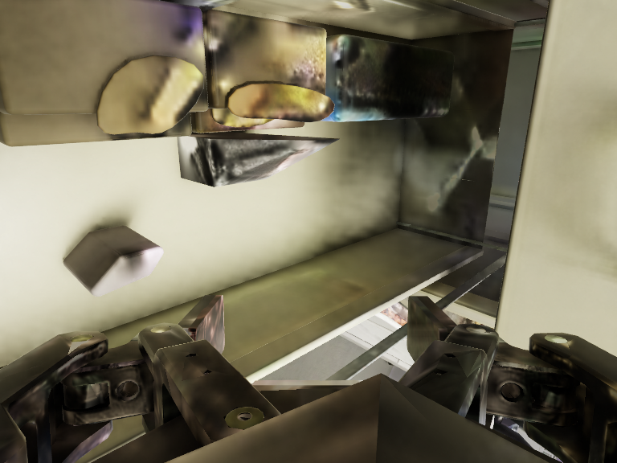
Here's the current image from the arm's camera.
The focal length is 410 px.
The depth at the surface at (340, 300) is 0.470 m.
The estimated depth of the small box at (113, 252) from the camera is 0.329 m.
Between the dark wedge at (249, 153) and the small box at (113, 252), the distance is 0.142 m.
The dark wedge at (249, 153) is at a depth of 0.367 m.
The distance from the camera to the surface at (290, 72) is 0.352 m.
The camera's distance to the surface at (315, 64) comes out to 0.369 m.
